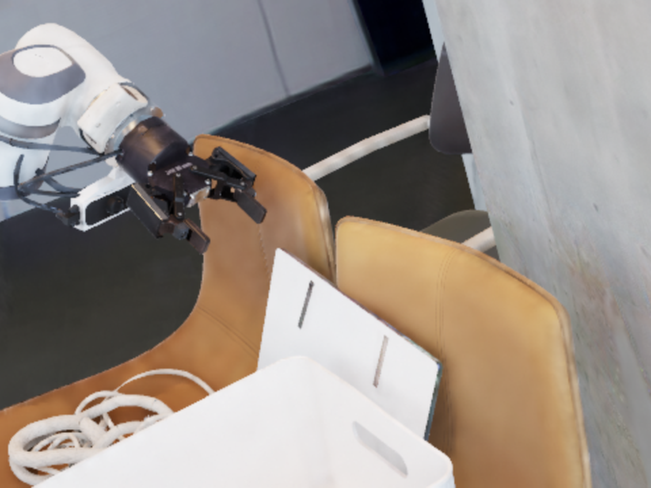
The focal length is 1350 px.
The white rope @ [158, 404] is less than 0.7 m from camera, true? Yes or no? No.
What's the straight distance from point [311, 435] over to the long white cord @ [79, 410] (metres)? Just about 0.44 m.
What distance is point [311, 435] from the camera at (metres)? Estimated at 1.41 m.
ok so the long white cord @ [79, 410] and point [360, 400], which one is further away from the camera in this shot That's the long white cord @ [79, 410].
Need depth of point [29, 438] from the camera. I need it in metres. I'd say 1.68 m.
